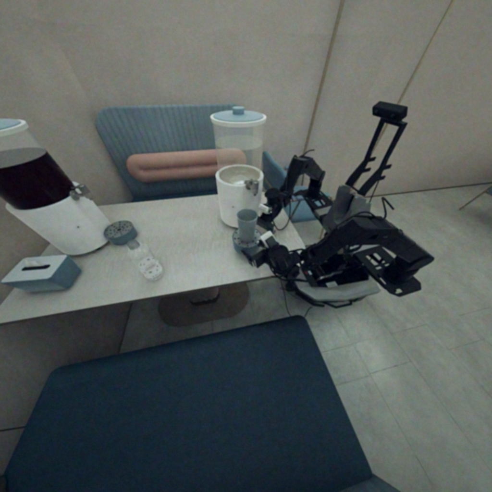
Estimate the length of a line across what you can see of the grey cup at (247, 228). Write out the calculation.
Physical size ≈ 12.6 cm
Edges: (247, 208), (247, 242)
Size in the image = 242 - 208 = 34 px
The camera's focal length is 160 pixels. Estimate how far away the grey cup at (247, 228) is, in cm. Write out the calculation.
Distance from the camera = focal length * physical size / size in the image = 160 * 12.6 / 34 = 59.3 cm
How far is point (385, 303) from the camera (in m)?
1.33
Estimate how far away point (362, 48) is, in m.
1.23
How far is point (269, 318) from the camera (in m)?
1.24
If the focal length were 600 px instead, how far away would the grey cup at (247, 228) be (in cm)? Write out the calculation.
Distance from the camera = focal length * physical size / size in the image = 600 * 12.6 / 34 = 222.4 cm
